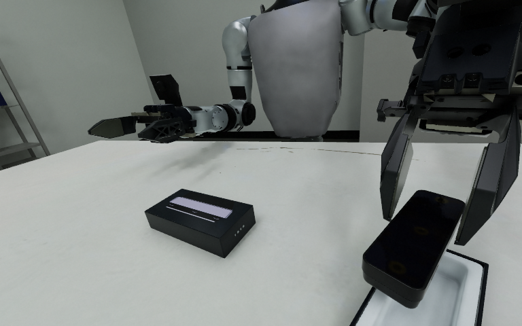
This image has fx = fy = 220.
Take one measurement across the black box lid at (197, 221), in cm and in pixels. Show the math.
Real size ~ 5.8 cm
Endpoints: (188, 243), (209, 194)
Size in the image = sqrt((209 - 188)**2 + (243 - 194)**2) = 53 px
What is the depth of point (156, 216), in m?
0.229
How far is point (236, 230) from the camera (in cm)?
20.2
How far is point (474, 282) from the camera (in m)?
0.126
